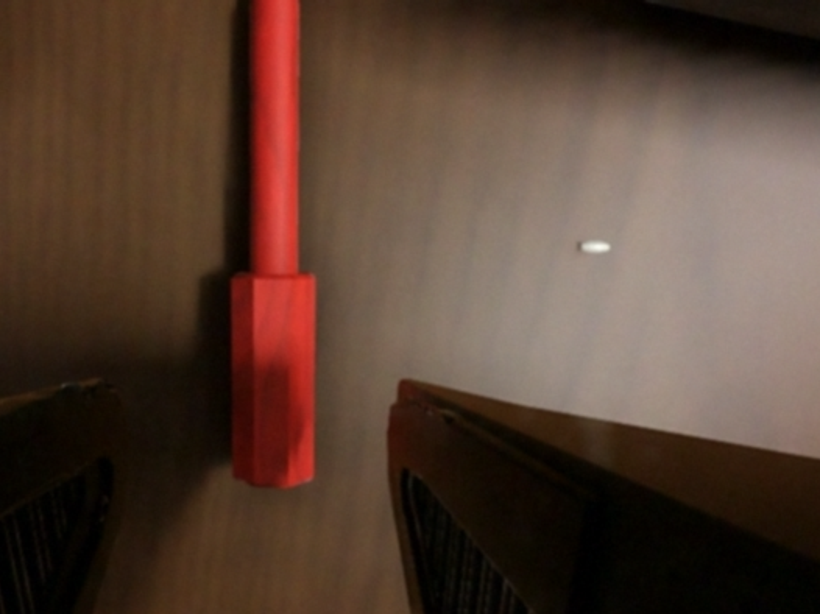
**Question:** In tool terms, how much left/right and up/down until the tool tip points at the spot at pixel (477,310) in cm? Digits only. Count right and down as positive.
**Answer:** (+3.7, -0.3)

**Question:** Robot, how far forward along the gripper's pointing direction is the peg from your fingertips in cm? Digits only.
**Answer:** 2.0

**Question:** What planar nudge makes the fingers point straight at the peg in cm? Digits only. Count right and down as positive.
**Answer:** (-0.2, -0.1)

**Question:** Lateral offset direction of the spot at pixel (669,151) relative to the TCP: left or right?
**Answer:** right

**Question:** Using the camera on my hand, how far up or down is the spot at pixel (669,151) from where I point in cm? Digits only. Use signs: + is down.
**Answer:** -3.1

